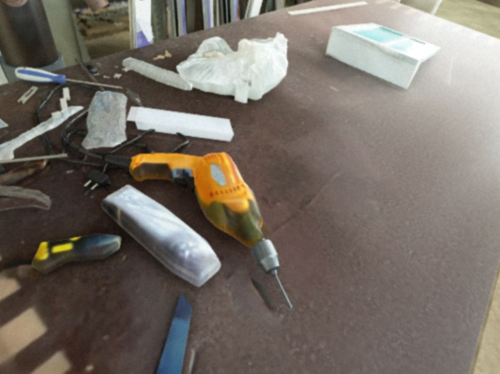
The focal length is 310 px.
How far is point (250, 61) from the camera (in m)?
0.853
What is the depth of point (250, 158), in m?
0.726
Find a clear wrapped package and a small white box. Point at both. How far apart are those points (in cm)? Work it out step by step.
Clear wrapped package: pixel (172, 231), depth ≈ 51.0 cm
Small white box: pixel (374, 42), depth ≈ 108.2 cm
Gap in the image plane ≈ 81.8 cm
Depth gap = 108.2 - 51.0 = 57.2 cm
Distance = sqrt(gap in the image plane^2 + depth gap^2) = sqrt(81.8^2 + 57.2^2) = 99.8 cm
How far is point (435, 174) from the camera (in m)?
0.786
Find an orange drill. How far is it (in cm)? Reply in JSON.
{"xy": [204, 177], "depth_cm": 57.9}
